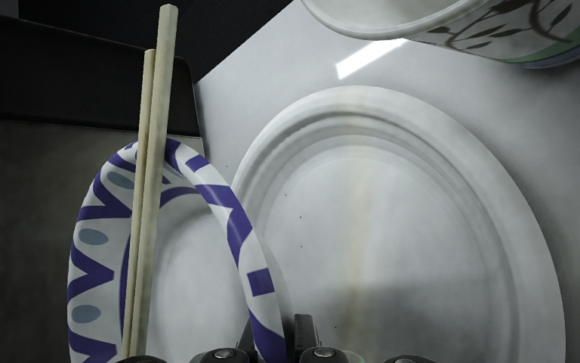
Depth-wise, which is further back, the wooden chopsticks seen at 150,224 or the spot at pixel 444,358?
I think the spot at pixel 444,358.
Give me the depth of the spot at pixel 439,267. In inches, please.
Roughly 8 in from the viewpoint.
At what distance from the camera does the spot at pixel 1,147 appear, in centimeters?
Roughly 25 cm from the viewpoint.
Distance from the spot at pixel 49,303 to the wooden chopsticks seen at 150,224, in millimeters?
roughly 162 mm
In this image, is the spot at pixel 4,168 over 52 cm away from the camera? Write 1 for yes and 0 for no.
0
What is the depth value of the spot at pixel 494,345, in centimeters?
Around 18 cm.
